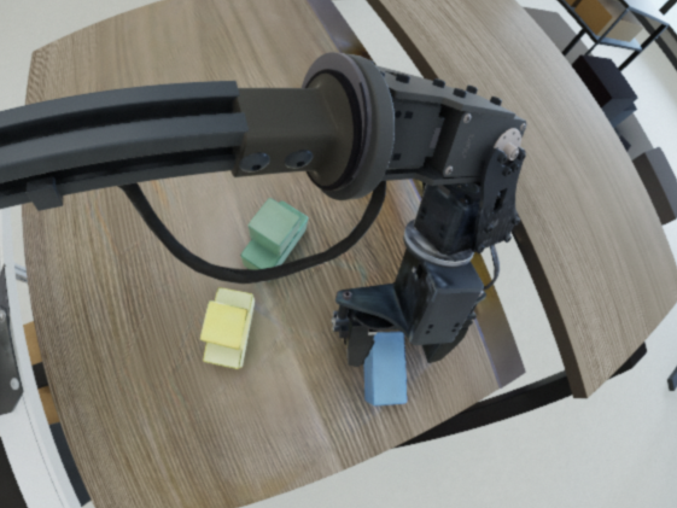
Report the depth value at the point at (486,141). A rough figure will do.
about 13 cm
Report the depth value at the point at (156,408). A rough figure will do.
about 26 cm
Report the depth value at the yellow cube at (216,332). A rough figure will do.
about 24 cm
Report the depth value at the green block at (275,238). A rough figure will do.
about 26 cm
